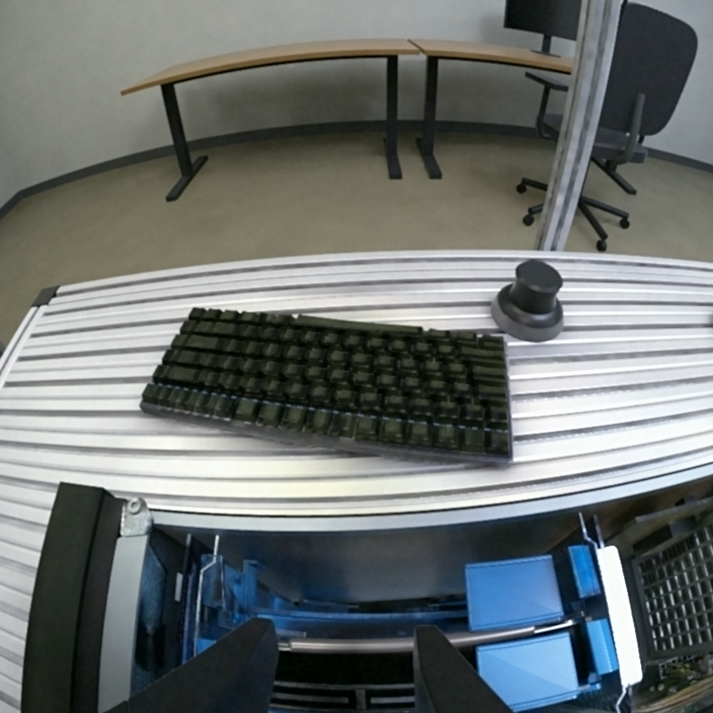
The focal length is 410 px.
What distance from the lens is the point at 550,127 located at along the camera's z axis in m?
1.416

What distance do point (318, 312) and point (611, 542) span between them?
35.0 cm

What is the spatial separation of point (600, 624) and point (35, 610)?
0.161 metres

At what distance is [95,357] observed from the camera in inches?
15.12

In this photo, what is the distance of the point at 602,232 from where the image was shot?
1.525 m

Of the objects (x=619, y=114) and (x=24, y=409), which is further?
(x=619, y=114)

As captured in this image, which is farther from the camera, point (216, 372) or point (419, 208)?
point (419, 208)

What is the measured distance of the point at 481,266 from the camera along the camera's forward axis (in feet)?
1.456

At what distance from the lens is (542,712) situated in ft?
0.302

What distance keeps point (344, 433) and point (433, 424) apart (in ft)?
0.218

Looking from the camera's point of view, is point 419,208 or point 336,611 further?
point 419,208

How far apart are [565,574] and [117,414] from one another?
38.4 cm

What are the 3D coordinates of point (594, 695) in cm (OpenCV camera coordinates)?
(7.1, 10.7, 8.0)

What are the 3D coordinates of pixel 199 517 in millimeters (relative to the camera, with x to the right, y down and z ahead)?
(-44, 44, 101)

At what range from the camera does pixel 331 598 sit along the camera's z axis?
20.6 centimetres

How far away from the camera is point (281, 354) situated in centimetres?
34.0

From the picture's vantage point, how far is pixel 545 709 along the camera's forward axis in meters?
0.095
